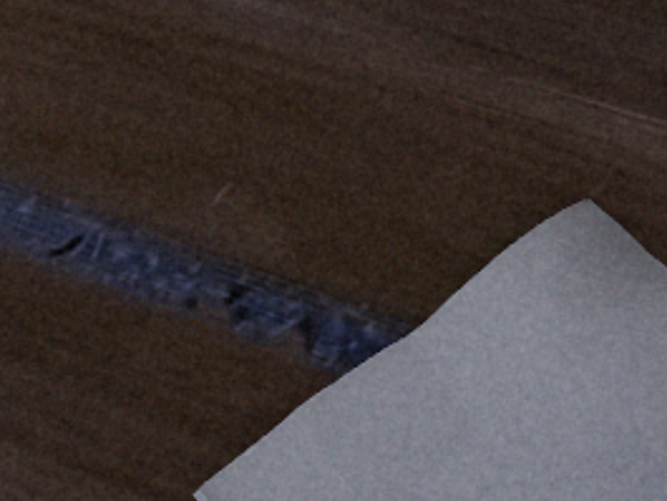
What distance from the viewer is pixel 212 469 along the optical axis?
0.958 feet

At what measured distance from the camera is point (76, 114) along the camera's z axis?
36.1cm

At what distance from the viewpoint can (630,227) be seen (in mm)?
300

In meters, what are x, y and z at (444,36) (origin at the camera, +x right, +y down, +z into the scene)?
(0.037, -0.068, 0.346)

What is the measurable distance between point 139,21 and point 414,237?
130 millimetres

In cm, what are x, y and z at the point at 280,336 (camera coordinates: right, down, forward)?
(-1.5, 2.5, 30.7)

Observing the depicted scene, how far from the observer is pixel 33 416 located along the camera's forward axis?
312mm

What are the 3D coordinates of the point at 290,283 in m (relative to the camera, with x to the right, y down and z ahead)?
(-0.012, 0.010, 0.315)

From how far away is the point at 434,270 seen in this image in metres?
0.307

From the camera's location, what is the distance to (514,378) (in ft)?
0.914

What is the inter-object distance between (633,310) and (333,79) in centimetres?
12.8

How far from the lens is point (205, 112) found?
35.1cm

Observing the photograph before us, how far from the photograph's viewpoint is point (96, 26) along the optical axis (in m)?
0.378

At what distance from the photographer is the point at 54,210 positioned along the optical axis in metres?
0.345
